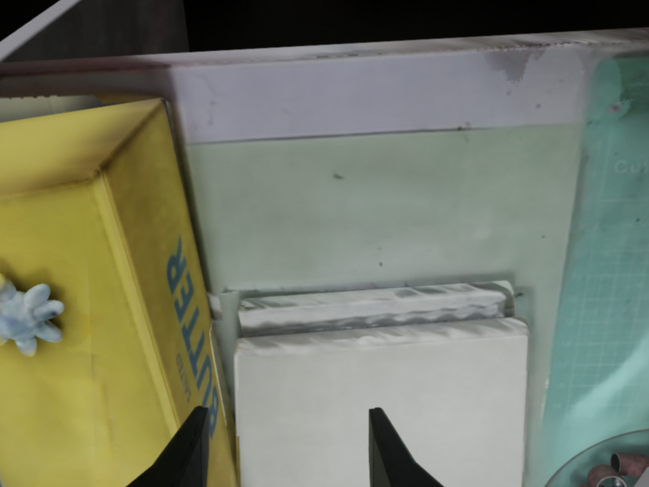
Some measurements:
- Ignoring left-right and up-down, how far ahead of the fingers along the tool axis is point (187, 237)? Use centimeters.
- ~10.6 centimeters.
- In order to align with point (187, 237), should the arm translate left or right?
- Left.
